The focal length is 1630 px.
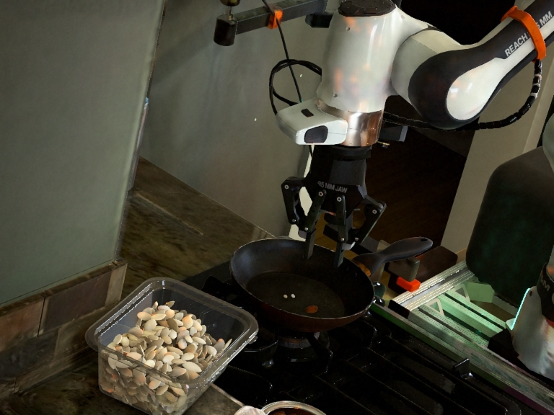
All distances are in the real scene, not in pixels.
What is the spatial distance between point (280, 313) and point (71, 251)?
0.481 metres

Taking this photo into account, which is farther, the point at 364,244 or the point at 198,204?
the point at 364,244

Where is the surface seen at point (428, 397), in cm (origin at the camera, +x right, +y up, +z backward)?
(20.5, -25.6, -219.4)

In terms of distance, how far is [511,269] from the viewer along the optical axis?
2591 millimetres

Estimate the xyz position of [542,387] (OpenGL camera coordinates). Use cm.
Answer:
(39.0, -26.5, -239.7)

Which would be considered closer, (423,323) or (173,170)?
(423,323)

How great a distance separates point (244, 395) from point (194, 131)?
75.1cm

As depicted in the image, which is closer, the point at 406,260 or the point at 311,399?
the point at 311,399

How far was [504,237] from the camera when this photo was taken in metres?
2.584

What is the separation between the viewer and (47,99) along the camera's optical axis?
1.555m

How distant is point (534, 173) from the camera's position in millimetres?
2558

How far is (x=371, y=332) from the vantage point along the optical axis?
7.263 feet

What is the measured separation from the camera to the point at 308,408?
5.603 feet

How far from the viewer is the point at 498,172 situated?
2583 millimetres

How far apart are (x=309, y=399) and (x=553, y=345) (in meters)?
0.475

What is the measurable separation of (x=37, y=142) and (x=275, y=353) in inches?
28.01

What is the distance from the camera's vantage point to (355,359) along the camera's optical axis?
2173 mm
